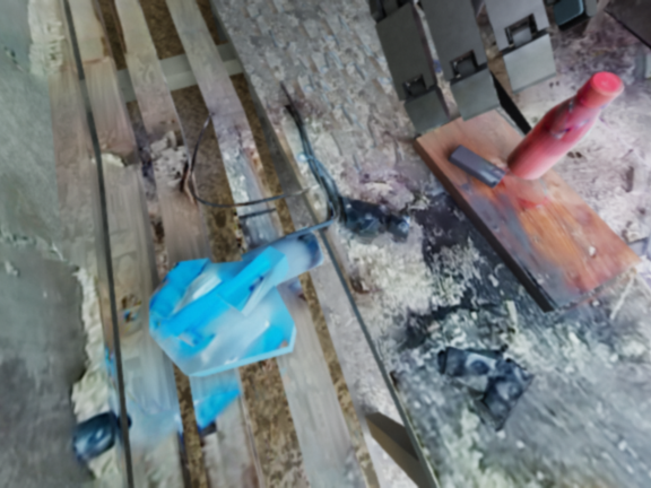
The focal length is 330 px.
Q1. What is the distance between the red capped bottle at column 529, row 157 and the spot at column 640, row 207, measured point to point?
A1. 132.1 centimeters.

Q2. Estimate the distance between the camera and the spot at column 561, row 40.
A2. 177.8 centimeters.

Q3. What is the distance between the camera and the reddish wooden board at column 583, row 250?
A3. 51.6 centimeters.

